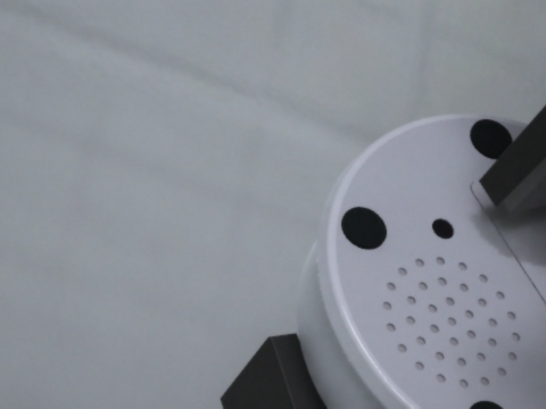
how far is it the point at 282,202 to the point at 377,165
Answer in inches. Answer: 6.8 in
How much distance separates the camera from the point at 74,157 in inches? Answer: 28.6 in
Tell me how far into the scene the point at 377,165 sits, measured from the camera. Answer in inches. Answer: 22.5 in
Compute the norm of the vector from the point at 75,218 to the point at 74,157. Answer in inches. Answer: 0.8 in
What depth would a depth sensor at the camera report for the point at 208,93 in inches? Answer: 29.8 in
Distance, the point at 48,61 to the point at 208,93 in inches? Answer: 1.8 in
Can you tell me whether the point at 325,387 or the point at 75,218 is closer to the camera? Answer: the point at 325,387
